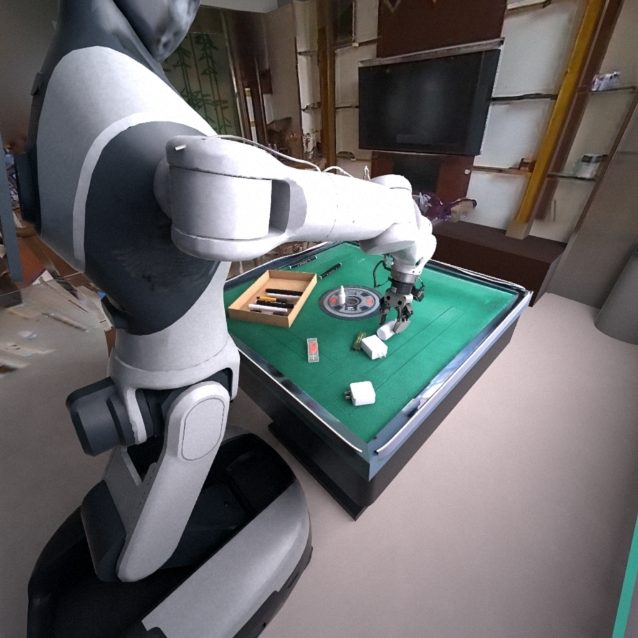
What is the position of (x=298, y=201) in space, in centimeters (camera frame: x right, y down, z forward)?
(-2.5, -14.3, 37.2)

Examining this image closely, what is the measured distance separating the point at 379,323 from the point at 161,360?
59.9cm

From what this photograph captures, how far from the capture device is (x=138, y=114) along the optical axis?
34.6cm

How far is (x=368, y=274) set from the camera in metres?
1.26

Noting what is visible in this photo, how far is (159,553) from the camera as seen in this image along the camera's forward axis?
71.9 centimetres

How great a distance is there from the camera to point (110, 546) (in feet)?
2.15

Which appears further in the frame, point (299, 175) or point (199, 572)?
point (199, 572)

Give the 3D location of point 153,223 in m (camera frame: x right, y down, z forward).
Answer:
(-0.218, -0.126, 0.404)

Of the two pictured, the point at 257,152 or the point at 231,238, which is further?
the point at 231,238

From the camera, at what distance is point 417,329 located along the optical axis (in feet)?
3.08

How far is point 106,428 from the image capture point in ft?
1.88

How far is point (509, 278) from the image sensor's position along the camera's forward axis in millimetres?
2381

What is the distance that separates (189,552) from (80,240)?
88.4 cm

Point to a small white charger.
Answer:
(366,396)

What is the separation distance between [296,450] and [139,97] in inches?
53.39

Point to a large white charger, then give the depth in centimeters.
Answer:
[374, 342], 84.5 centimeters

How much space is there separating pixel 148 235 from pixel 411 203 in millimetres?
399

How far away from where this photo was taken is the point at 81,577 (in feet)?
2.90

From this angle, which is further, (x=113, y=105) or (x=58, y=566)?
(x=58, y=566)
